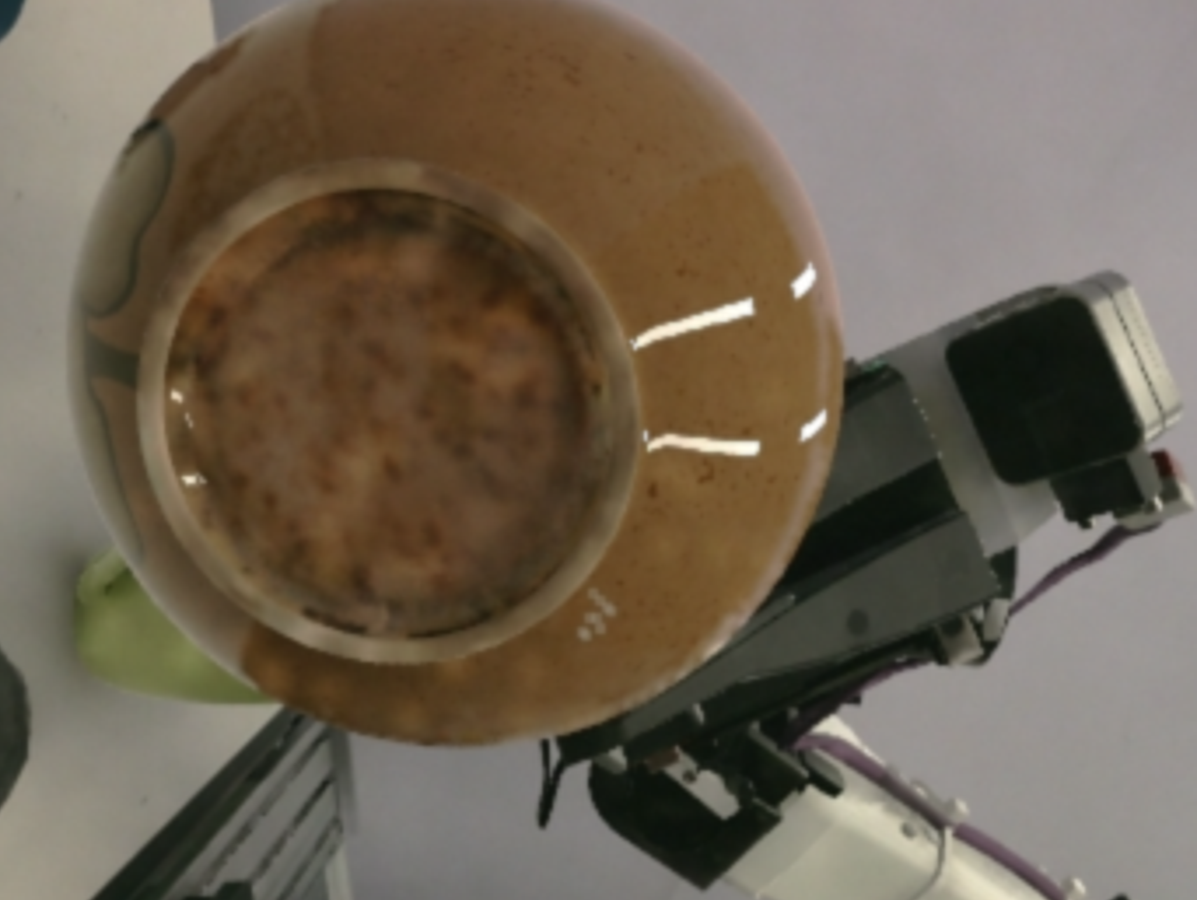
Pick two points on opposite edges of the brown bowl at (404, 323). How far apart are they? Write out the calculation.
Actual size: about 11.2 cm
Edges: (63, 358), (842, 358)
Size in the image = 842 - 63 = 779 px
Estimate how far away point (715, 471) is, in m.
0.164
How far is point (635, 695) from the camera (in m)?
0.186
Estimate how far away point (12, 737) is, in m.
0.083
